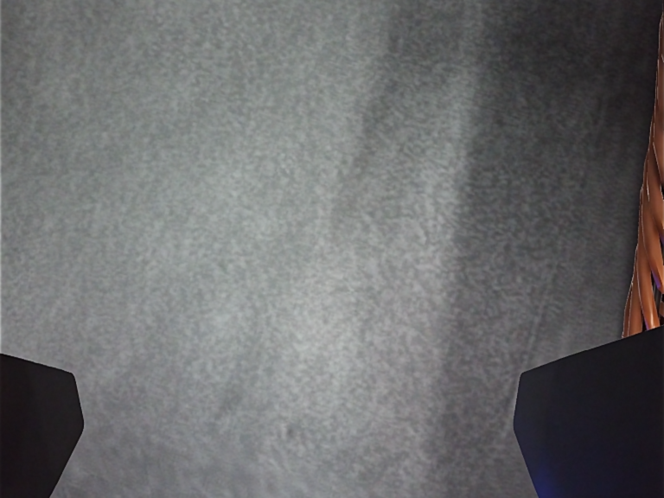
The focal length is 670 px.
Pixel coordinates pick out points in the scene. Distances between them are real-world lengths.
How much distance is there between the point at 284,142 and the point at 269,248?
0.037 meters

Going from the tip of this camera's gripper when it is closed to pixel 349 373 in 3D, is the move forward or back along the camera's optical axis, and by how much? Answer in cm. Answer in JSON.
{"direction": "forward", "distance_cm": 11.2}

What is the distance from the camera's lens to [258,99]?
231mm

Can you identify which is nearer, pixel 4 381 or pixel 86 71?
pixel 4 381

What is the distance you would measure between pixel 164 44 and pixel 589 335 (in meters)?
0.176

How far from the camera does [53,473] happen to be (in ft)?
0.336

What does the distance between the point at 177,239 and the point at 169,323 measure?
0.094 ft

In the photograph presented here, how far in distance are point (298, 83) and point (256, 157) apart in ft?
0.097

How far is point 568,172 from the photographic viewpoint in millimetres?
228

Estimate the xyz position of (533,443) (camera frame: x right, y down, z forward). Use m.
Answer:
(0.031, 0.030, 0.103)

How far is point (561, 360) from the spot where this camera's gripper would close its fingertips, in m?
0.044

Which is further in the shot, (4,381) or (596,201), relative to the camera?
(596,201)

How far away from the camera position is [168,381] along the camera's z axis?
226 millimetres

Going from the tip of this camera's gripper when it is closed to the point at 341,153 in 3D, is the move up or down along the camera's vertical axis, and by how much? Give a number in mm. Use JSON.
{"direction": "up", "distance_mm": 58}

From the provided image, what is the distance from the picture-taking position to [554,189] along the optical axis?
0.228 metres

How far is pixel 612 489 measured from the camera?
0.253ft

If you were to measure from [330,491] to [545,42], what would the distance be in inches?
6.67

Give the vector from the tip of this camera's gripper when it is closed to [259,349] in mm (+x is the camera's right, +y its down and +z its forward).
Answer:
(-19, 9, 113)

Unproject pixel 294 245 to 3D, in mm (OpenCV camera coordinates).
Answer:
(-13, -1, 228)

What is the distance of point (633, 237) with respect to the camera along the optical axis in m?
0.226

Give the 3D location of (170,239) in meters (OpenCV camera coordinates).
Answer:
(-0.055, -0.003, 0.229)

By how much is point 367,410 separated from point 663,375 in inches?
6.52

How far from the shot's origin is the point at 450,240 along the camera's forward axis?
227 mm

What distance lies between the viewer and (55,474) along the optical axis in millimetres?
103
